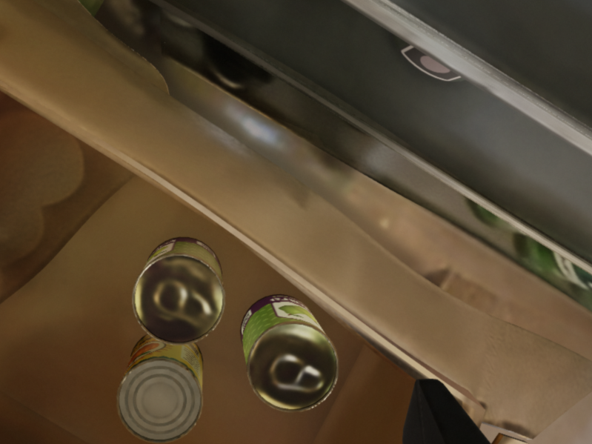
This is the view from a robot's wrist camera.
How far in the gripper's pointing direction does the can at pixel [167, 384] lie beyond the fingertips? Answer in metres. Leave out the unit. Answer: 0.245
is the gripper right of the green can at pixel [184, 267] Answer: Yes
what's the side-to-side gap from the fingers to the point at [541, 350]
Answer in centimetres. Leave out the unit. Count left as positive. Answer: -19.3
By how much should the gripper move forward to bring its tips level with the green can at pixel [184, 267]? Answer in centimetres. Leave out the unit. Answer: 28.1
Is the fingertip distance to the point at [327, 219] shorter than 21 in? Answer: Yes
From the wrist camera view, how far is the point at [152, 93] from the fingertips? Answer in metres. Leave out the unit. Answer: 0.355
